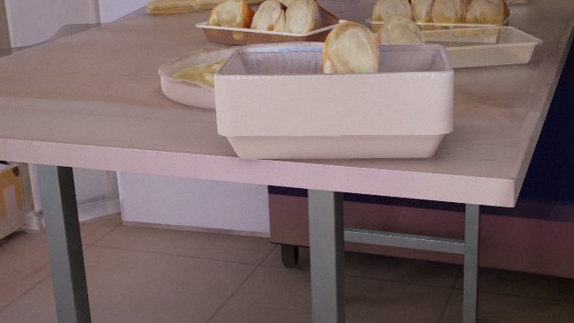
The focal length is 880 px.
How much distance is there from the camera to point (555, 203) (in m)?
2.295

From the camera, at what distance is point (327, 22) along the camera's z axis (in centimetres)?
129.8

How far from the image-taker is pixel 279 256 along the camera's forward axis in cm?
277.5

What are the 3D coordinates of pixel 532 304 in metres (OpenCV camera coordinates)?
(0.677, 0.392, 2.406)

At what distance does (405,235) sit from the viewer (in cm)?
231.7

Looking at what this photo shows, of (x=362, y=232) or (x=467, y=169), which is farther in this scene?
(x=362, y=232)

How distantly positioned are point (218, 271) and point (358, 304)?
480mm

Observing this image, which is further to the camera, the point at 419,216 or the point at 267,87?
the point at 419,216

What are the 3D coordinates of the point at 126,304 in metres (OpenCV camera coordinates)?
(-0.456, 0.408, 2.502)

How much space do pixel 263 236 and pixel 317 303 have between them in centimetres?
183.0

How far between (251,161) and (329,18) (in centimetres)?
54.8

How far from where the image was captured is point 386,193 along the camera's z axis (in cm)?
76.9

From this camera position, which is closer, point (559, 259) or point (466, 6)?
point (466, 6)

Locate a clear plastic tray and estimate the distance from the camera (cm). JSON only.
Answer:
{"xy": [469, 41], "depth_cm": 122.6}

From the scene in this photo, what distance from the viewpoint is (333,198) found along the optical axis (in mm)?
1044

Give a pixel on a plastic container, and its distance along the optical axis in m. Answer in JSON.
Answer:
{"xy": [289, 118], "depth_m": 0.770}

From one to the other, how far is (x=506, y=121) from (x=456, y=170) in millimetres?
166

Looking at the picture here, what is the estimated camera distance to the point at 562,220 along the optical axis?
230.3 centimetres

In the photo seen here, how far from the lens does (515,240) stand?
2.366 m
